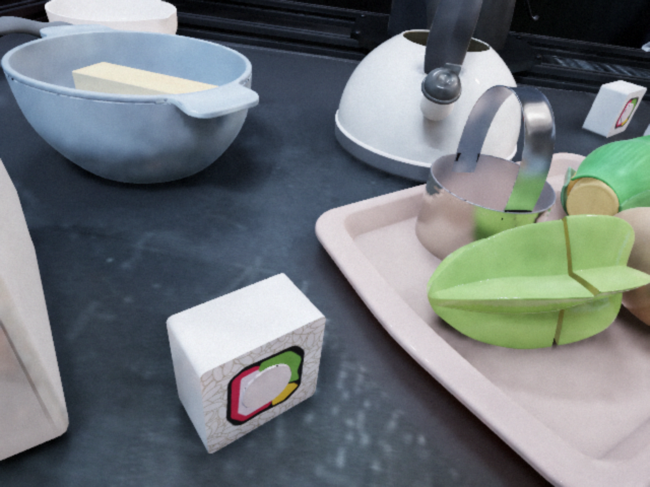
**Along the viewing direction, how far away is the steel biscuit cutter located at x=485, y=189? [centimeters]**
23.0 cm

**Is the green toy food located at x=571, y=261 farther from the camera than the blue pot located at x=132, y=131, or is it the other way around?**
The blue pot

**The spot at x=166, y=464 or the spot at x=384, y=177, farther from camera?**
The spot at x=384, y=177

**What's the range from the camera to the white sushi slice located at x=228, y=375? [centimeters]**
10.9 cm

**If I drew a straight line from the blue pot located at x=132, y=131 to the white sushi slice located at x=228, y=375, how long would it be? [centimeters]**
13.4 cm

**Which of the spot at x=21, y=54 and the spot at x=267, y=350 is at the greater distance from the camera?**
The spot at x=21, y=54

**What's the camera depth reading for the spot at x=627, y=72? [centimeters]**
56.8 cm

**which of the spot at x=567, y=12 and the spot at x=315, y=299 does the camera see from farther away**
The spot at x=567, y=12

